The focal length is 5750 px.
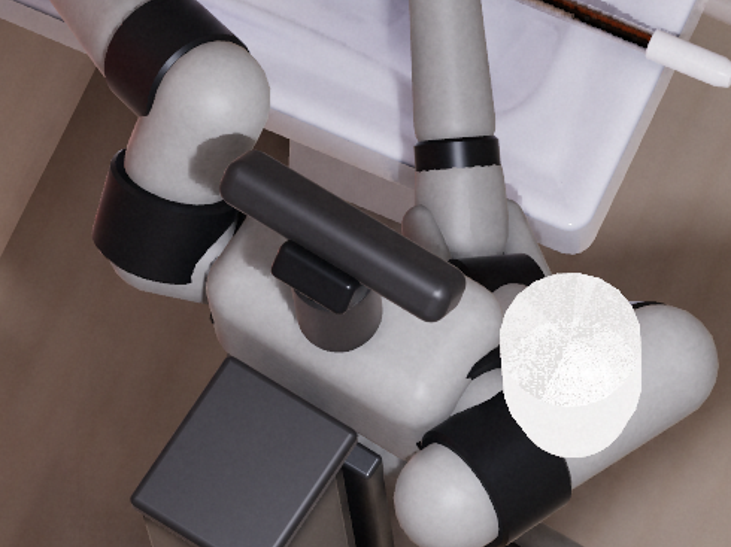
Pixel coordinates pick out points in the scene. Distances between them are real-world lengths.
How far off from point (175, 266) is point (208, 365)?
1.271m

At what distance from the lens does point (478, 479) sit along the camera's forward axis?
3.938 meters

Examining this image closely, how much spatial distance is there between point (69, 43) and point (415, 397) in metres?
0.721

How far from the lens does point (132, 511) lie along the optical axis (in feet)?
17.199

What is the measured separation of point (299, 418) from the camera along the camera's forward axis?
3.977 metres

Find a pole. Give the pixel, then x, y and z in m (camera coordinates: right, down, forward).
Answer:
(698, 64), at (0.258, -0.161, 4.457)

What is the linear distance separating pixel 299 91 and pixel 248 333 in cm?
52.8

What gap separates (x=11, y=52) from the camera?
5.076 m

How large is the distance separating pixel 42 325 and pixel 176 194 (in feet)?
4.338

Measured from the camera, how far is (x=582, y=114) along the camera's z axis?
4495 mm

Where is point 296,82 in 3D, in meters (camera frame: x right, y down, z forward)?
(-0.054, -0.149, 4.504)

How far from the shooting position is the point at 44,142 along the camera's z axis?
5313 mm

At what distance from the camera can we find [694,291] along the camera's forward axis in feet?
17.340

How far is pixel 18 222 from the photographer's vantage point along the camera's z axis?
5339 millimetres

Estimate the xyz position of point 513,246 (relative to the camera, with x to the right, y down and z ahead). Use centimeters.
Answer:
(11.0, -2.0, 428.4)
